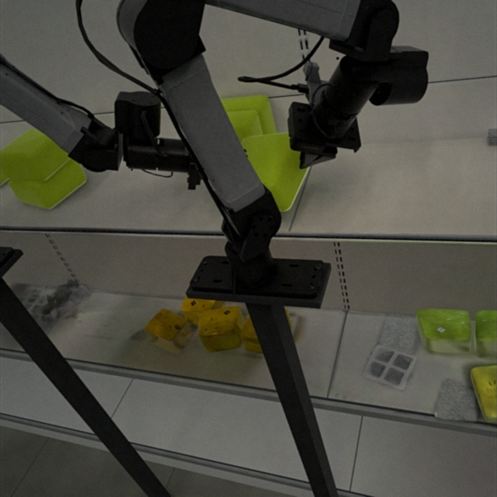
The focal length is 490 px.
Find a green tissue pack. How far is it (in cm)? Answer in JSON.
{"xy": [456, 327], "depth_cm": 111.8}
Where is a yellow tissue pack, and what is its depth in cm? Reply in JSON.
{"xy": [217, 336], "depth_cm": 126.8}
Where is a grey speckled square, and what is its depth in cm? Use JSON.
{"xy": [455, 401], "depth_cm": 104.8}
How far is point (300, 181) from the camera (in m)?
0.783
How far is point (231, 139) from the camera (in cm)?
57.2
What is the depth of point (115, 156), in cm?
80.0
